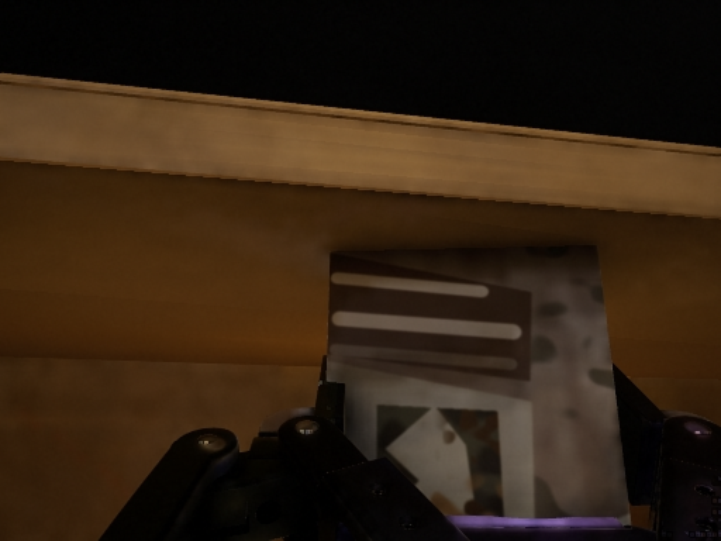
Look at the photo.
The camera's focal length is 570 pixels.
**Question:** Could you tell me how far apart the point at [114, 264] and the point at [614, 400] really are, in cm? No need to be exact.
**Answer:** 14 cm

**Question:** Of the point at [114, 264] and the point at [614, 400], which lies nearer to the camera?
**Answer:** the point at [614, 400]

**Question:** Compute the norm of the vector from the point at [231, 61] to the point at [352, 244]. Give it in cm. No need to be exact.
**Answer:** 5 cm

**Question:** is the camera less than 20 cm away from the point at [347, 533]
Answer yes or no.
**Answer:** yes

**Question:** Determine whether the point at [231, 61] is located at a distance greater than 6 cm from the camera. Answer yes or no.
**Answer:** yes

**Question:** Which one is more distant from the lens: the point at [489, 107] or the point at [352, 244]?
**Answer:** the point at [352, 244]

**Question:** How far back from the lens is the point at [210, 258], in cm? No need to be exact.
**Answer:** 16 cm

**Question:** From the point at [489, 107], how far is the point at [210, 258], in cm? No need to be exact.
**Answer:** 9 cm

